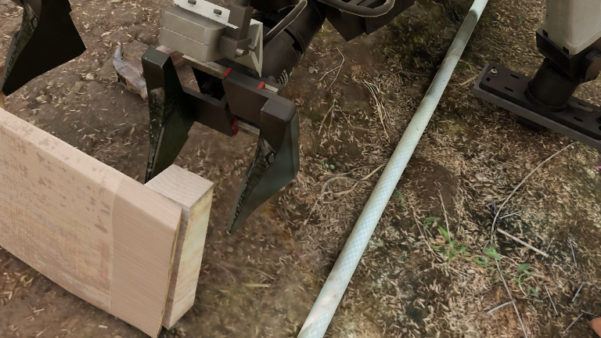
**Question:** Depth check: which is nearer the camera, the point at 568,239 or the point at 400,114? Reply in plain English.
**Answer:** The point at 568,239 is nearer.

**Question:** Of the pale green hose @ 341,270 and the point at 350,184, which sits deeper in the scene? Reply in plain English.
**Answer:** The point at 350,184 is more distant.

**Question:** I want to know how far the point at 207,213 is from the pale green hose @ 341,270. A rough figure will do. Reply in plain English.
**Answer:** About 21 cm apart.

